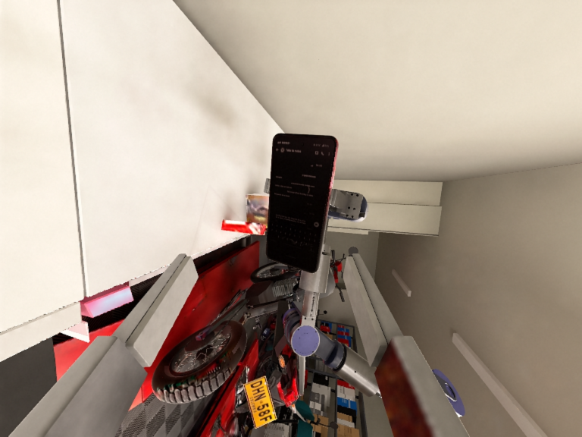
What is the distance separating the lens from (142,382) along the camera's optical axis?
3.09 inches

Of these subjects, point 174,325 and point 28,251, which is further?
point 174,325

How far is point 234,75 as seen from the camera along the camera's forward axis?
1.479ft

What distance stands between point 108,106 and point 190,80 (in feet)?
0.516

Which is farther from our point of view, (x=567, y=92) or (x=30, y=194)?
(x=567, y=92)

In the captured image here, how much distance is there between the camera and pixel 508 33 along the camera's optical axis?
335 mm

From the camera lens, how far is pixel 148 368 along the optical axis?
4.115 feet

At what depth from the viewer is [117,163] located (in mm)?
228

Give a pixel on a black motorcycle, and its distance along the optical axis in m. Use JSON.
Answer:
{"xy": [221, 363], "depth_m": 1.113}

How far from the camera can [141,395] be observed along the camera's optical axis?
1.229 metres

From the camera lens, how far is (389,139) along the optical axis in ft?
3.176

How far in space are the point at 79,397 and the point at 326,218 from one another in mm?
208

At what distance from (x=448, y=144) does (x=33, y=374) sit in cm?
193.3

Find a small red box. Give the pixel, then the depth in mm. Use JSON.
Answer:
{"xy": [259, 229], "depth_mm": 425}

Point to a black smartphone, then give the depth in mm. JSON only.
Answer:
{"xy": [296, 201], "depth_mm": 238}

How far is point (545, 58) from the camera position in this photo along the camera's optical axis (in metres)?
0.386

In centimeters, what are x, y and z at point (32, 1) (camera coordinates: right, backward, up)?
(-21.3, -15.9, 17.8)

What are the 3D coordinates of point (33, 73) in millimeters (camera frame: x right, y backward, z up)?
(-216, -162, 122)

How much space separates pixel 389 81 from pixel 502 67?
0.221 meters

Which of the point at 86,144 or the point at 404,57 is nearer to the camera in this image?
the point at 86,144
